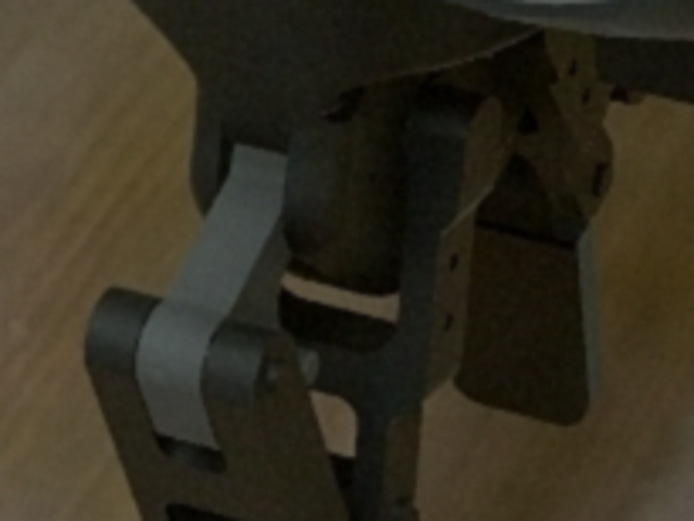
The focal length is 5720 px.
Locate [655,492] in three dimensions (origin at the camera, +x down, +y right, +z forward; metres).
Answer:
(0.038, 0.050, 0.931)

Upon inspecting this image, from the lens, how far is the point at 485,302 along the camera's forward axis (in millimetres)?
837

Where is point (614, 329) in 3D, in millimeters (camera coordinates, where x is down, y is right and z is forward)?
(12, 45, 958)

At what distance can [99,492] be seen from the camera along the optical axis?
0.942 meters

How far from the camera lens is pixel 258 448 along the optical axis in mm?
728

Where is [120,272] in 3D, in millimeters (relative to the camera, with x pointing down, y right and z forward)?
(2, -39, 979)

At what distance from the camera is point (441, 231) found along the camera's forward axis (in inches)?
29.60

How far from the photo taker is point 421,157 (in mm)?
749

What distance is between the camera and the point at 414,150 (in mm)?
749

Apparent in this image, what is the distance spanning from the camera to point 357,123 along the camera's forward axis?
2.402ft

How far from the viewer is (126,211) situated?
990 mm

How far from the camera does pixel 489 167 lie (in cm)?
75.6
